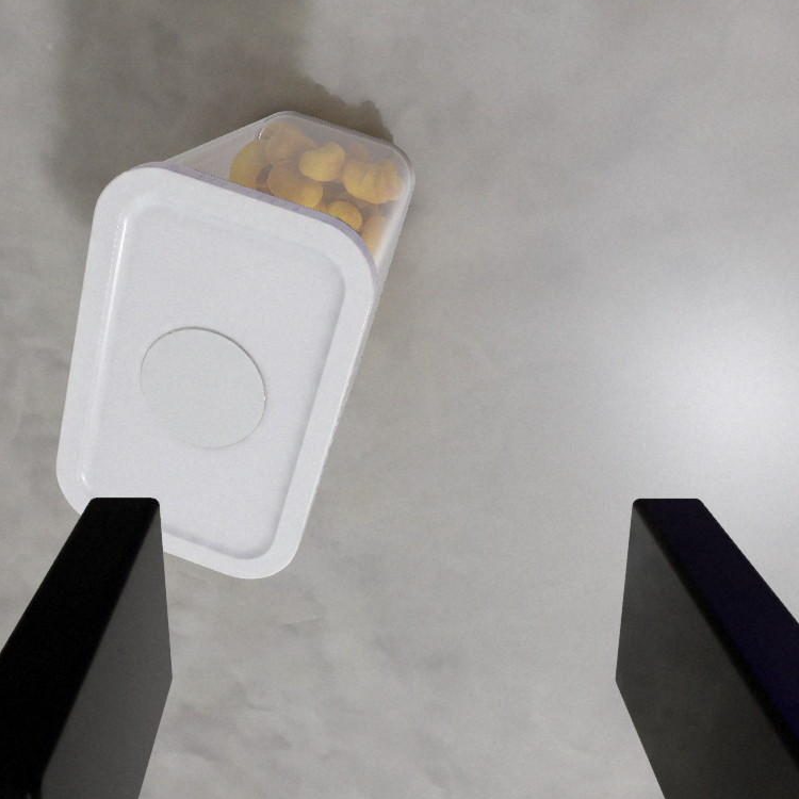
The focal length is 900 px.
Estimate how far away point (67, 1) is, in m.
0.46
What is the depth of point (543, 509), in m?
0.51
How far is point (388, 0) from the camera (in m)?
0.43
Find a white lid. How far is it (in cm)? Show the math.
Location: (186, 342)
Edges: (75, 330), (341, 412)
Size in the image = √((341 - 75)² + (412 - 330)²) = 278 px
Actual size ≈ 10.6 cm
Depth = focal length · actual size / size in the image = 900 · 10.6 / 278 = 34.3 cm
